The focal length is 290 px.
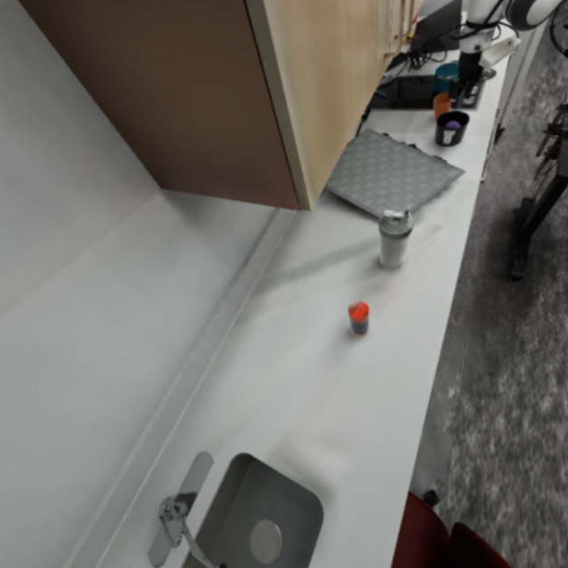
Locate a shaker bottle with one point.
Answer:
[399, 235]

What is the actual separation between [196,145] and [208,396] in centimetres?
69.6

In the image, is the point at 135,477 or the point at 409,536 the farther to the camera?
the point at 409,536

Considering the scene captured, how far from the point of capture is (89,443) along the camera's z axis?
0.616 meters

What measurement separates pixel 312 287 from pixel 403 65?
142.3 centimetres

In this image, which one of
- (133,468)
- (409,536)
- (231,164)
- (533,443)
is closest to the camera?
(231,164)

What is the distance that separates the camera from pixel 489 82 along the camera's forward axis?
4.241ft

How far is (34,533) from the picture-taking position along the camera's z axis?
559mm

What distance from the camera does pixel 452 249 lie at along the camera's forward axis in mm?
910

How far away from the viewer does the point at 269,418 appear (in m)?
0.783

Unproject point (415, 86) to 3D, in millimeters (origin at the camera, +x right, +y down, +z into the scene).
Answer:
(647, -967, 1405)

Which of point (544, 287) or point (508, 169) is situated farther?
point (508, 169)

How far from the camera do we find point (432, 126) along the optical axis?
1.231 meters

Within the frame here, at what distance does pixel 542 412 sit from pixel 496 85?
1.504 m

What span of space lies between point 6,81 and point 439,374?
1.815m

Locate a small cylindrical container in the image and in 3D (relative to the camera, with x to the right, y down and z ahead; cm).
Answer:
(360, 330), at (21.1, 13.0, 79.2)

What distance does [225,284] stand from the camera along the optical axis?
905 millimetres

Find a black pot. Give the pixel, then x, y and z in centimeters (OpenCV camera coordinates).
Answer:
[458, 135], at (67.0, -56.9, 110.2)

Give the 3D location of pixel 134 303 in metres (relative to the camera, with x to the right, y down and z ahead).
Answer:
(-0.329, 0.044, 0.626)

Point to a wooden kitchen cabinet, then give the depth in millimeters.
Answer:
[323,36], 356 millimeters

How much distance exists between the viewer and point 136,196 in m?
0.568
